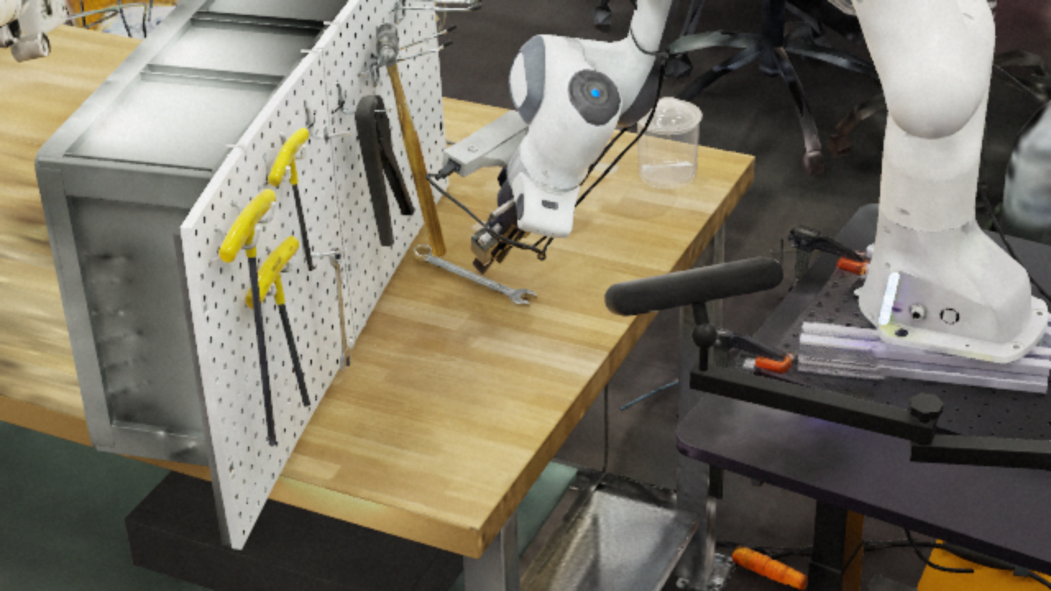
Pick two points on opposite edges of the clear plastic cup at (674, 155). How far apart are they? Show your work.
Real size ~ 8.3 cm
Opposite edges: (639, 155), (697, 155)
Size in pixels = 697 - 639 = 58 px
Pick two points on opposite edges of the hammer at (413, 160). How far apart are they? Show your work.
Real size ~ 31.3 cm
Opposite edges: (382, 23), (435, 256)
Size in pixels = sqrt((435 - 382)**2 + (256 - 23)**2) = 239 px
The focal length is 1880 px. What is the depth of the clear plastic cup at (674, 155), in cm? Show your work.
Distance from the camera = focal length * real size / size in pixels = 1880 * 8.3 / 58 = 269.0 cm
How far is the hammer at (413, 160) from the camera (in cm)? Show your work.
Distance from the camera = focal length * real size / size in pixels = 1880 * 31.3 / 239 = 246.2 cm
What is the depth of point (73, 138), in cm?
200.1
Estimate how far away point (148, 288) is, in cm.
204.4
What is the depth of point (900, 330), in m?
2.23
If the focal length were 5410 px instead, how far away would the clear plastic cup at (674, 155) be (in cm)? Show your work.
Distance from the camera = focal length * real size / size in pixels = 5410 * 8.3 / 58 = 774.2 cm
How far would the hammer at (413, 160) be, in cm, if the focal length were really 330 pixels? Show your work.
Distance from the camera = focal length * real size / size in pixels = 330 * 31.3 / 239 = 43.2 cm
